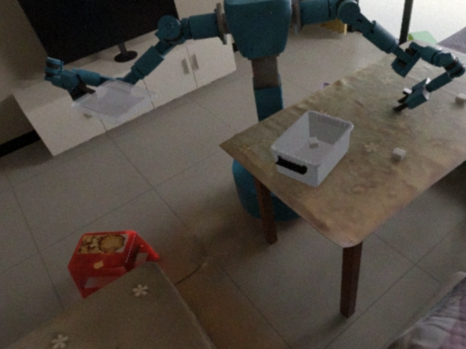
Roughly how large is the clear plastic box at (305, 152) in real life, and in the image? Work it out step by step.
True span ≈ 31.5 cm
Endpoints: (286, 175), (335, 117)
Apparent span = √((335 - 286)² + (175 - 117)²) = 76 px
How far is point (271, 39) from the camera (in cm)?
166.6
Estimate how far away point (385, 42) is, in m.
1.691
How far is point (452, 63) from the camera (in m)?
1.490
